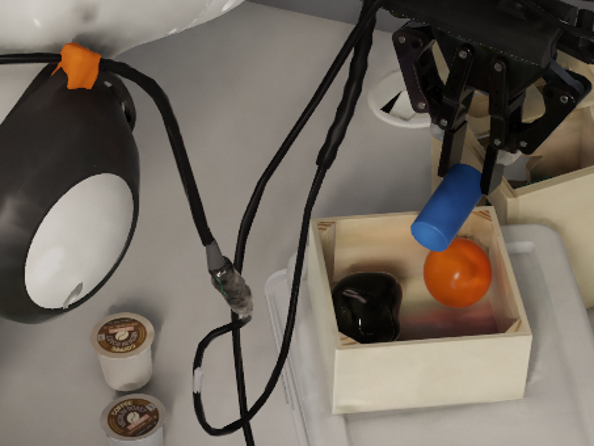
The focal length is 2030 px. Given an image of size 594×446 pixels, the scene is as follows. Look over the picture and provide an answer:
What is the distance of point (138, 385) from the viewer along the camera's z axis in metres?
1.574

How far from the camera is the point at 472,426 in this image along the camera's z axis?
1370 millimetres

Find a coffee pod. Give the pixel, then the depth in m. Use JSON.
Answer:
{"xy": [122, 428], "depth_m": 1.489}

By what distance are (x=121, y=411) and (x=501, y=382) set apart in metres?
0.299

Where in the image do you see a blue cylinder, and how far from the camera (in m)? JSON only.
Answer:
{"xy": [450, 202], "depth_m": 1.364}

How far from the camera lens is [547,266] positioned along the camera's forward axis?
147.7cm

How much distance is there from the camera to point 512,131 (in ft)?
4.430

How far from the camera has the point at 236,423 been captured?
47.36 inches

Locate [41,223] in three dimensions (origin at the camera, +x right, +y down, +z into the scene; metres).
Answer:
(-0.111, 0.000, 0.875)

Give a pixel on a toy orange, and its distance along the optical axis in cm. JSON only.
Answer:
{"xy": [453, 285], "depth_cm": 141.8}

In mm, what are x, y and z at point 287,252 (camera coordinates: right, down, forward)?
(-8, 25, 1685)

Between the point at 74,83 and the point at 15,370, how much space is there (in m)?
0.739

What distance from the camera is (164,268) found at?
1.679 metres

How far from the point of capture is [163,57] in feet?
6.206

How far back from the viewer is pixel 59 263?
887 millimetres

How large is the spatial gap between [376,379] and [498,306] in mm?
122

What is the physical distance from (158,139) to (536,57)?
658mm
